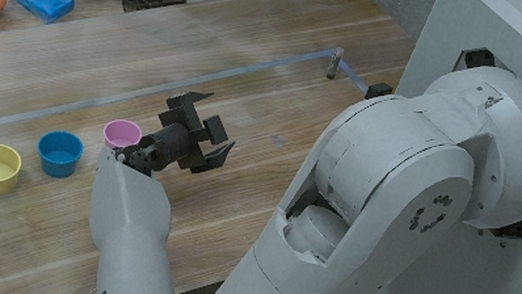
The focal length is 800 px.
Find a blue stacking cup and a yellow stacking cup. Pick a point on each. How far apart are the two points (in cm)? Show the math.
Blue stacking cup: pixel (55, 145), depth ≈ 147.8 cm
Yellow stacking cup: pixel (1, 167), depth ≈ 144.2 cm
Difference in the image plane ≈ 10.1 cm
Depth difference = 147.8 - 144.2 = 3.6 cm
Distance = √(difference in the image plane² + depth difference²) = √(10.1² + 3.6²) = 10.7 cm
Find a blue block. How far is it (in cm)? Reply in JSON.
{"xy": [46, 8], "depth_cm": 184.0}
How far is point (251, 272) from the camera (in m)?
0.77
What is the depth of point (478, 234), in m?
0.82
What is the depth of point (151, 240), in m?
1.09
